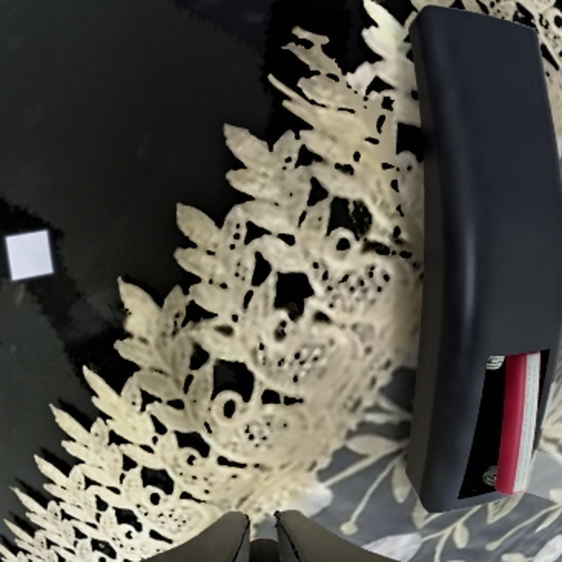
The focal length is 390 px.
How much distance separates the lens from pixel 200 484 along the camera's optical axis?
0.386 feet

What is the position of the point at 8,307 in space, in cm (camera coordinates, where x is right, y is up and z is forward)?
(-9.1, -1.0, 10.8)

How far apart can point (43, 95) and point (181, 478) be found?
0.133 m

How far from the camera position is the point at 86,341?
0.364 ft

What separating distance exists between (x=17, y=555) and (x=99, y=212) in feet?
0.560

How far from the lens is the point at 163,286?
0.109 m

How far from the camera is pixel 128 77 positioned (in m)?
0.098

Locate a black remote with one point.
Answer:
(473, 275)

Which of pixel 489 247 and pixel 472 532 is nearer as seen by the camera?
pixel 489 247

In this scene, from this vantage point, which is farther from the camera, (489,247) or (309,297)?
(309,297)

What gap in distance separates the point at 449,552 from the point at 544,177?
15.0 centimetres

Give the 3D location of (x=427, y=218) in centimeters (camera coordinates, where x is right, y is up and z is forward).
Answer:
(4.0, 1.7, 10.1)

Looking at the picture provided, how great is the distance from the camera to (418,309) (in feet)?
0.361

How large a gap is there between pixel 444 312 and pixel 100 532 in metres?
0.148

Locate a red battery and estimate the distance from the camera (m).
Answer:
(515, 386), 0.092 m

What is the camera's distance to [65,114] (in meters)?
0.099

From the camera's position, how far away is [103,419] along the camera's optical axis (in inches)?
4.55

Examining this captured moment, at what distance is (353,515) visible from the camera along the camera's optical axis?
0.122 metres

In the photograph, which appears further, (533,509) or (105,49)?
(533,509)
